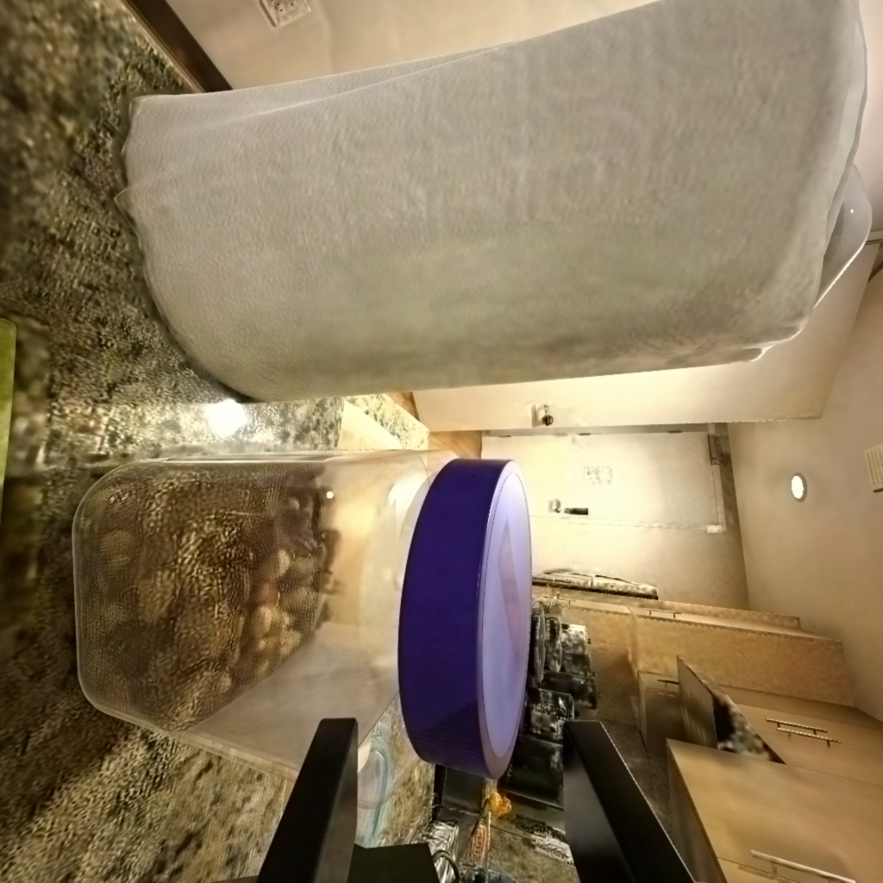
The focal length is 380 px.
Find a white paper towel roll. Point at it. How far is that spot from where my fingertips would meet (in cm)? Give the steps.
Where the fingertips would meet: at (462, 762), depth ≈ 7.5 cm
White paper towel roll: at (439, 217), depth ≈ 13.7 cm
Ahead = object depth − fingertip depth = 13.7 − 7.5 = 6.2 cm
Right of the fingertips ≈ -0.5 cm
Down from the fingertips ≈ -14.3 cm
Straight-line distance = √(ahead² + right² + down²) = √(6.2² + (-0.5)² + (-14.3)²) = 15.6 cm
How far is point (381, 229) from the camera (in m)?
0.14
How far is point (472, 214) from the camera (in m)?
0.13
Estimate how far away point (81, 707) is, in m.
0.17
